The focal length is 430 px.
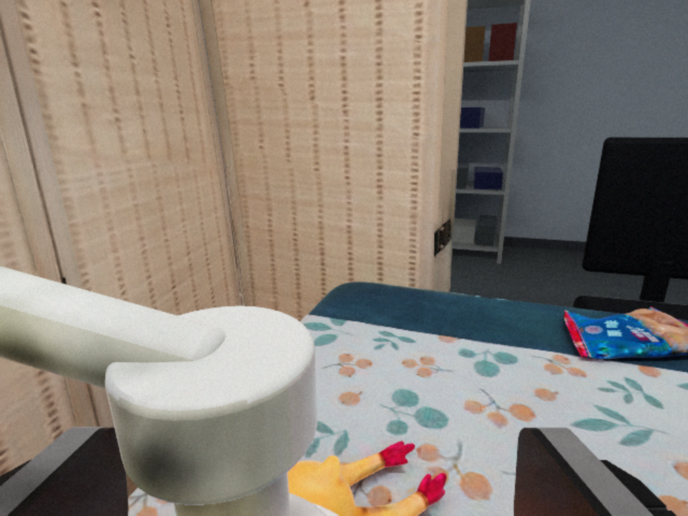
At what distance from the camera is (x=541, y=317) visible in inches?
26.77

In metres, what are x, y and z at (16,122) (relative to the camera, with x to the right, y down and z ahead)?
(-0.329, -0.137, 0.435)

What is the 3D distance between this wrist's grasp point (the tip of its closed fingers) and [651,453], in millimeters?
465

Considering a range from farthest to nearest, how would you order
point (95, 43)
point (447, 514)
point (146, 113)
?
1. point (146, 113)
2. point (95, 43)
3. point (447, 514)

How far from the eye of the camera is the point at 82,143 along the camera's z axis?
52.9 centimetres

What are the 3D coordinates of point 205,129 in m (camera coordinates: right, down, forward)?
(-0.276, -0.257, 0.864)

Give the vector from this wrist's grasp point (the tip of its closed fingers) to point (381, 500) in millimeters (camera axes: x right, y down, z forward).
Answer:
(35, 163, 281)

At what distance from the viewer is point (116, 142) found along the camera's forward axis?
0.593 metres

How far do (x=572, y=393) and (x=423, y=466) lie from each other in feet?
0.710

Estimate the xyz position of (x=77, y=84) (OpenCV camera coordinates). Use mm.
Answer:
(-320, -209, 520)

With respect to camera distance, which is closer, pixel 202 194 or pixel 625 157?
pixel 202 194

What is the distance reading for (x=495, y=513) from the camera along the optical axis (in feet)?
1.137

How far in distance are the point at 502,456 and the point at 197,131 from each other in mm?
739

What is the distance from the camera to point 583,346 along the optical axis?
573 mm

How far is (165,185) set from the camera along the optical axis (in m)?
0.715

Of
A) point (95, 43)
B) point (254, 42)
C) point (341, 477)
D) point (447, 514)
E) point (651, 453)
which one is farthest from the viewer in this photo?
point (254, 42)

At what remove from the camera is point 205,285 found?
2.836 ft

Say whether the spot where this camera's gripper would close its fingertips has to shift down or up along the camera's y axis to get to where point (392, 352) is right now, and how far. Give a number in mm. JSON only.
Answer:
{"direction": "down", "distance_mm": 88}

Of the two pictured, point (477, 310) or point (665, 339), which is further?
point (477, 310)

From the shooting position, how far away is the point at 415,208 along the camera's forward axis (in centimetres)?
81.0

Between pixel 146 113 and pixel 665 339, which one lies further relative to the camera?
pixel 146 113

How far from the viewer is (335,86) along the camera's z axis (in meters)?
0.795

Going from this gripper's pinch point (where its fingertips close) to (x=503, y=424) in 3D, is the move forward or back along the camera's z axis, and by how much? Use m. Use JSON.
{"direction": "forward", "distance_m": 0.369}

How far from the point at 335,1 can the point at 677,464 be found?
0.791m

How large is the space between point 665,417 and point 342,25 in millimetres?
733

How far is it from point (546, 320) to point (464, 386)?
0.242 meters

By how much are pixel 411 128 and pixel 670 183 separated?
1025 mm
